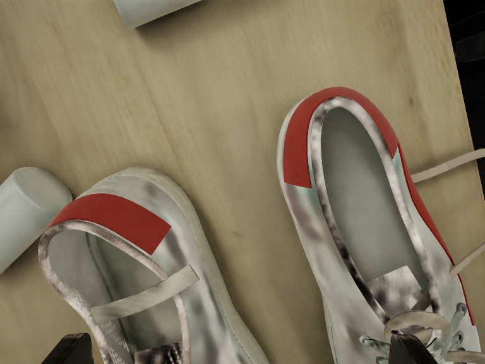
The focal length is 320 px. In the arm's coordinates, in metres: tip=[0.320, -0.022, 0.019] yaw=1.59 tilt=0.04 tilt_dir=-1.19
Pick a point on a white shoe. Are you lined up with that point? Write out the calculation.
White shoe: at (423, 303)
Where the gripper would land: (246, 229)
Offset right in the picture ≈ 0.078 m
Offset up in the picture ≈ -0.007 m
Picture right, in the arm's axes = (cos(yaw), sin(yaw)) = (cos(1.59), sin(1.59)) = (-0.019, 1.000)
Picture up, in the arm's axes = (-sin(yaw), cos(yaw)) = (-1.000, -0.019)
Move = offset right · picture right + offset up · picture up = 0.078 · (-0.019, 1.000) + (-0.007) · (-1.000, -0.019) = (0.006, 0.078) m
New position = tip + move = (0.320, -0.022) + (0.006, 0.078) = (0.326, 0.056) m
Length of the move = √(0.006² + 0.078²) = 0.078 m
Lined up (within 0.02 m)? 0.078 ≥ 0.02, so no
